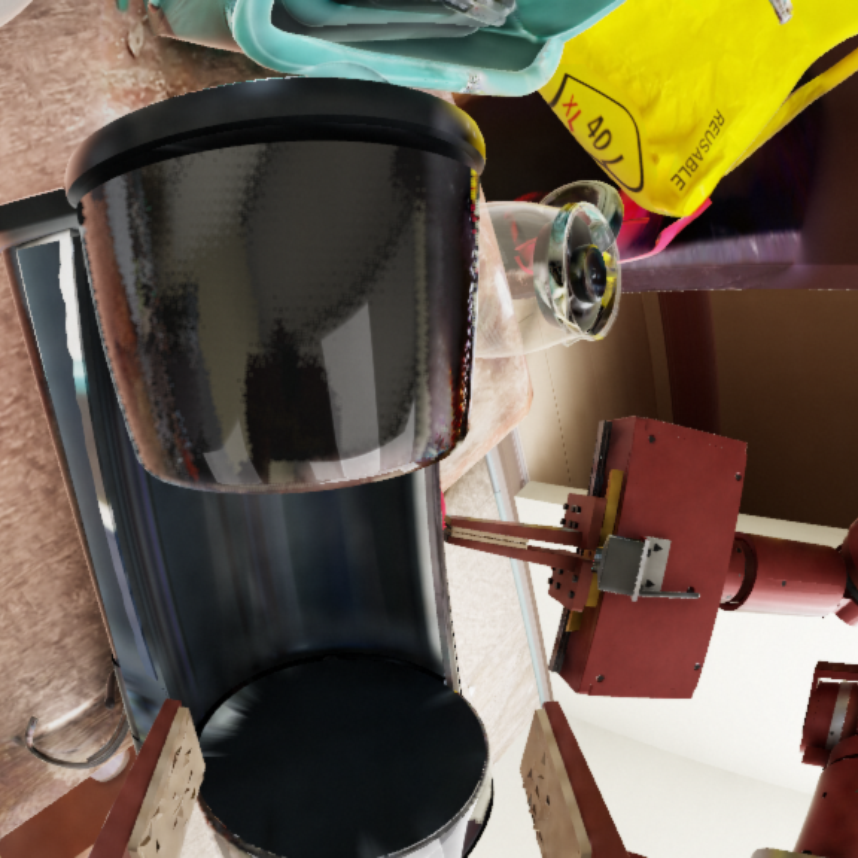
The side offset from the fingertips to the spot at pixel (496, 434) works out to 4.7 inches right.
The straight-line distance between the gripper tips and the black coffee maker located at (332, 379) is 3.3 inches.
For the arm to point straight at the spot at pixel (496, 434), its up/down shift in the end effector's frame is 2.2 inches down.
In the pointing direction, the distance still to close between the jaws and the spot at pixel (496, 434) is 15.8 inches.
